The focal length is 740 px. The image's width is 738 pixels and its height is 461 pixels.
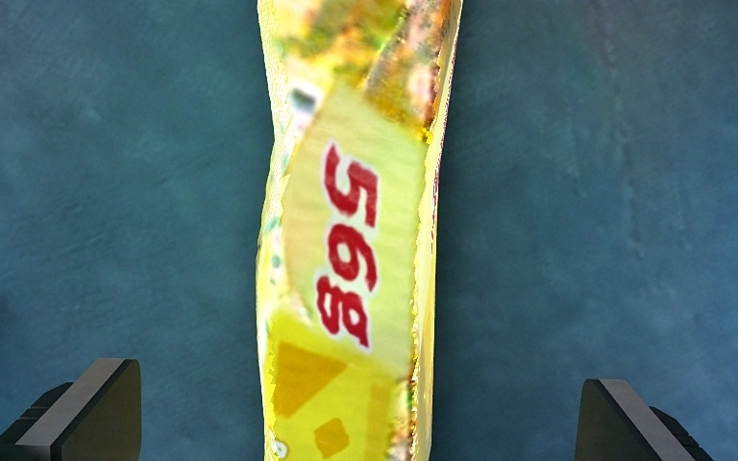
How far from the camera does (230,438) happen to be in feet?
0.85

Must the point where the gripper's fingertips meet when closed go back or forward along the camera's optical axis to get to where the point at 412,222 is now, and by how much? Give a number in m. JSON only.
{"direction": "forward", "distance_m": 0.039}

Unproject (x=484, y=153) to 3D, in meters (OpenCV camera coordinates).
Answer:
(0.038, -0.025, 0.240)

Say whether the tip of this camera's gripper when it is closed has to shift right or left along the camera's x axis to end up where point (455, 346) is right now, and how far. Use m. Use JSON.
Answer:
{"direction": "right", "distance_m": 0.032}

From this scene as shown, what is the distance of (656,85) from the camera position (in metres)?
0.24

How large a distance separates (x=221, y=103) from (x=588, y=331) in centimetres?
14.5

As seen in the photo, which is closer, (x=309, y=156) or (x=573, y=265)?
(x=309, y=156)

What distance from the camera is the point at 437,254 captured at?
24.7 cm

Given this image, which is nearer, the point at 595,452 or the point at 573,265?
the point at 595,452

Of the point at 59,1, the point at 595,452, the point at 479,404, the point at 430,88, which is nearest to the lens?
the point at 595,452

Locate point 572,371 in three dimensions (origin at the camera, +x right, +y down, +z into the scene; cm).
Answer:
(7.0, 4.9, 25.5)

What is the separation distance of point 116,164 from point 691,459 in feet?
0.63

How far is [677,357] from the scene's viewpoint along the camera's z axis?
25.4cm

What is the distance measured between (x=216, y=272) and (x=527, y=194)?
10.6 centimetres

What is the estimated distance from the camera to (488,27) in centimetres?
23.3

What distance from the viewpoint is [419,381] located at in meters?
0.20

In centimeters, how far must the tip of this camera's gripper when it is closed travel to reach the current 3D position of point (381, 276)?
4.9

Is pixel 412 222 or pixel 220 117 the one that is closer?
pixel 412 222

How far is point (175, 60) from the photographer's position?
0.768 ft

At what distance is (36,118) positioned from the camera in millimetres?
237

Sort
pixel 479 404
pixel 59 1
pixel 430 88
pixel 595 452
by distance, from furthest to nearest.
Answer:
pixel 479 404 → pixel 59 1 → pixel 430 88 → pixel 595 452

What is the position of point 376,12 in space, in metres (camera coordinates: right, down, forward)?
(0.002, -0.054, 0.184)

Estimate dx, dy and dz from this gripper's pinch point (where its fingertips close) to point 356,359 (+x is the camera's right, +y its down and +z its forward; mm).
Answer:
(-2, 0, 49)

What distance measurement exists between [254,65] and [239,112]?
0.051 ft

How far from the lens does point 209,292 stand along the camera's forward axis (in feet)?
0.81

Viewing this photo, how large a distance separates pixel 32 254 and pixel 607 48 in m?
0.20

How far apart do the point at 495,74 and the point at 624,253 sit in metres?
0.07
